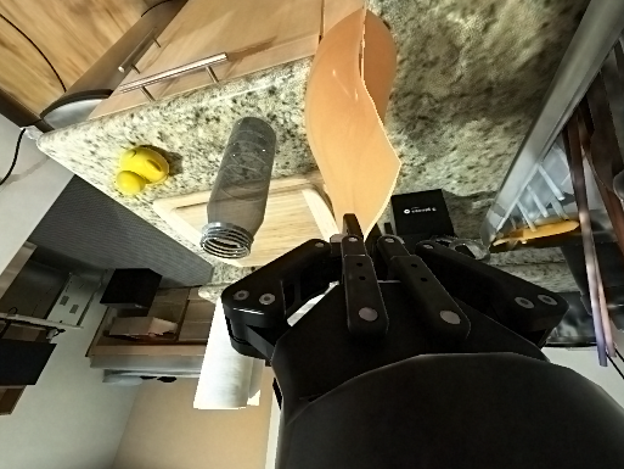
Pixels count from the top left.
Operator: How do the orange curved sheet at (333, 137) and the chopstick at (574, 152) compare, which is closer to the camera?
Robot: orange curved sheet
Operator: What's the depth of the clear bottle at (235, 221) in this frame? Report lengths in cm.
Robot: 27.0
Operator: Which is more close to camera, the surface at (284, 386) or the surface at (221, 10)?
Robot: surface at (284, 386)
